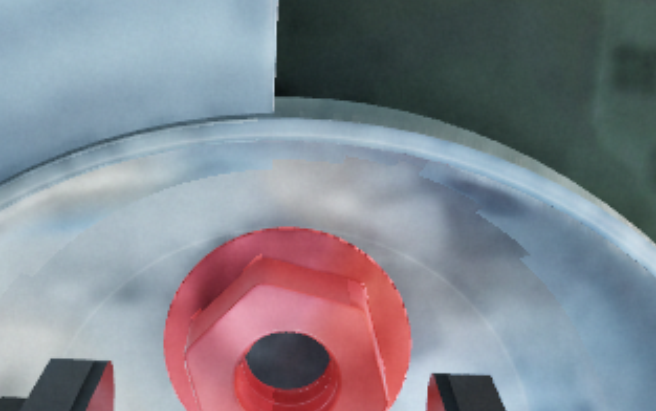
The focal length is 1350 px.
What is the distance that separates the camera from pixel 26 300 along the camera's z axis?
0.570 ft

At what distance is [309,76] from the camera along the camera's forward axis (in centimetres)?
17.7

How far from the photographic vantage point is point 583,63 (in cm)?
17.7

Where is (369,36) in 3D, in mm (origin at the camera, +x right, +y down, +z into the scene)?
(5, -22, 176)

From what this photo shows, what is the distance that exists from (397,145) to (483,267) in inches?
2.13

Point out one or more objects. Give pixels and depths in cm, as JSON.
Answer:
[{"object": "red toy", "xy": [315, 275], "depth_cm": 17.4}]

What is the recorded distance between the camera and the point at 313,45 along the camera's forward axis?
0.176m

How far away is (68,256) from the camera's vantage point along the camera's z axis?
0.566ft

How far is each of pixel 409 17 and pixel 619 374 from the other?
0.174ft

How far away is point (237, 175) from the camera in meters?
0.169

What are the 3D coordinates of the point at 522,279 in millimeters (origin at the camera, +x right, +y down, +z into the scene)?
(25, 10, 175)

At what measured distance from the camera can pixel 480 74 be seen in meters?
0.177

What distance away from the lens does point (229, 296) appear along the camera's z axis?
172mm
